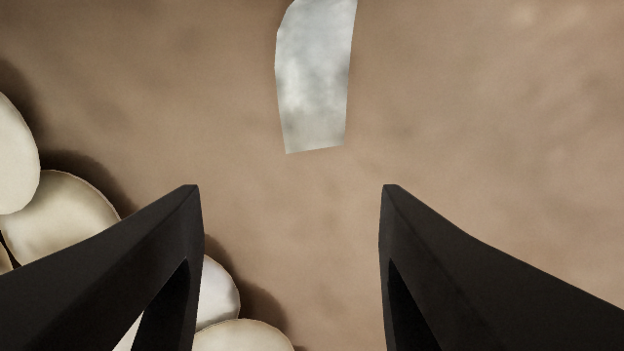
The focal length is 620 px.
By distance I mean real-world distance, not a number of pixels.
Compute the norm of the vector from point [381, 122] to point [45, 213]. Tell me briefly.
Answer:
The Euclidean distance from point [381, 122] to point [45, 213] measures 97 millimeters.
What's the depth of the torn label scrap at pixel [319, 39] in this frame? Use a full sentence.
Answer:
In this image, the depth of the torn label scrap at pixel [319, 39] is roughly 160 millimeters.
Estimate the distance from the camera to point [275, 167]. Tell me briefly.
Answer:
The depth at point [275, 167] is 182 millimeters.
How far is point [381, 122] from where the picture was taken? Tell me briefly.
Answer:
The photo places point [381, 122] at a depth of 174 millimeters.
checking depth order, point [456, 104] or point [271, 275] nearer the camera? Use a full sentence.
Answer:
The nearer to the camera, of point [456, 104] and point [271, 275], is point [456, 104].
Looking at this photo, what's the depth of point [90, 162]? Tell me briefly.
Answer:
Point [90, 162] is at a depth of 182 millimeters.
